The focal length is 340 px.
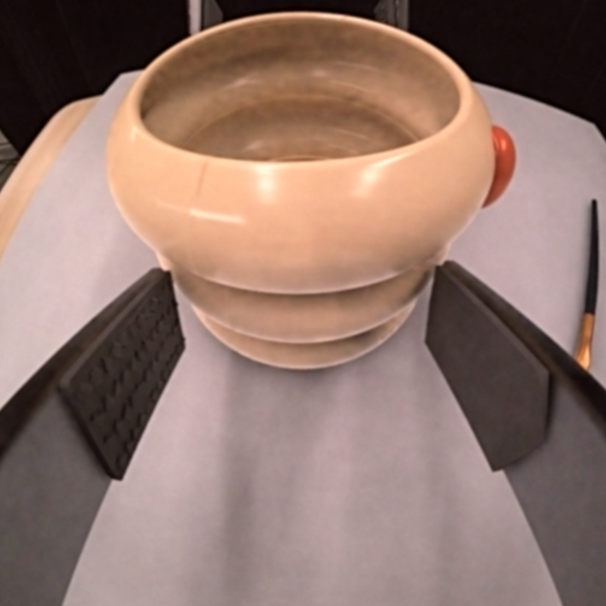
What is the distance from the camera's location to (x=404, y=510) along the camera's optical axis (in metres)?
0.113

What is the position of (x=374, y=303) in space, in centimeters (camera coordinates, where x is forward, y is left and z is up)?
(8.3, -1.8, 0.0)

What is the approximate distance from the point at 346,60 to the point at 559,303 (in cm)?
16.0

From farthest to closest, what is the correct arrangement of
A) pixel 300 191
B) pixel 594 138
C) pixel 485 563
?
1. pixel 594 138
2. pixel 485 563
3. pixel 300 191

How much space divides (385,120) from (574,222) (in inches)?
6.31

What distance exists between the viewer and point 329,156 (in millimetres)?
144

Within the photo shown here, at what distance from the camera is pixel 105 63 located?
0.840 meters

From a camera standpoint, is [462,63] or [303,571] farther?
[462,63]

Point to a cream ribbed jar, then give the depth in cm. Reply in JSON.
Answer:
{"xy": [347, 121], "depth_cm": 13.2}

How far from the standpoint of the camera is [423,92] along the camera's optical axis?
0.314 ft

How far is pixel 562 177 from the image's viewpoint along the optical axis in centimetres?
19.0

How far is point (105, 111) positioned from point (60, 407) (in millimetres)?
293

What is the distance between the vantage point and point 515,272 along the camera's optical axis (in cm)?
15.6

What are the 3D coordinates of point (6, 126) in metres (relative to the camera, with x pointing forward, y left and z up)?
(0.738, 1.032, 0.616)

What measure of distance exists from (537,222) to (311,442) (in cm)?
18.1

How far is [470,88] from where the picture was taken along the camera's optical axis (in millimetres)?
62

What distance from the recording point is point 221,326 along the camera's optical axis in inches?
4.54

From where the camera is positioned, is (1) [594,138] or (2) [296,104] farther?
(1) [594,138]
